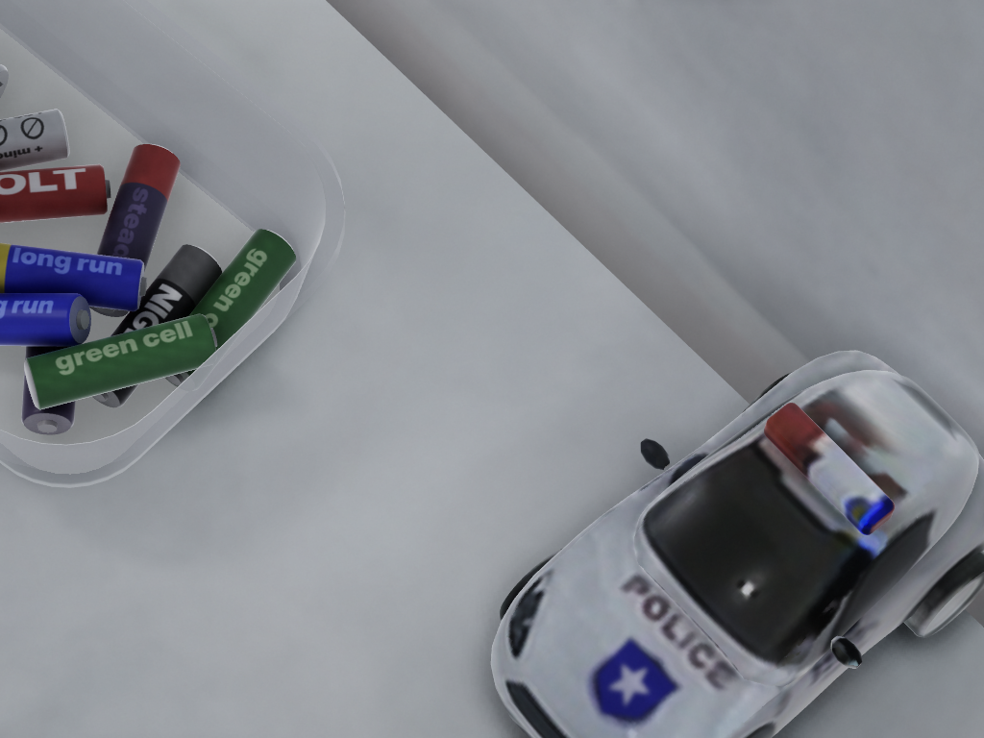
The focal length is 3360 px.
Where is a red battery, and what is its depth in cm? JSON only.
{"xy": [36, 191], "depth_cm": 91.4}
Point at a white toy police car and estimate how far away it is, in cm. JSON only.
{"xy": [746, 614], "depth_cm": 83.3}
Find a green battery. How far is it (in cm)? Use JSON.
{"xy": [53, 389], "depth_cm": 87.3}
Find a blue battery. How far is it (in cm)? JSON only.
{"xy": [73, 311], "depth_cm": 88.0}
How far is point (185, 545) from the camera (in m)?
0.885
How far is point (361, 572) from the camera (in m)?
0.885
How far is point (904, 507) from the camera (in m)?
0.836
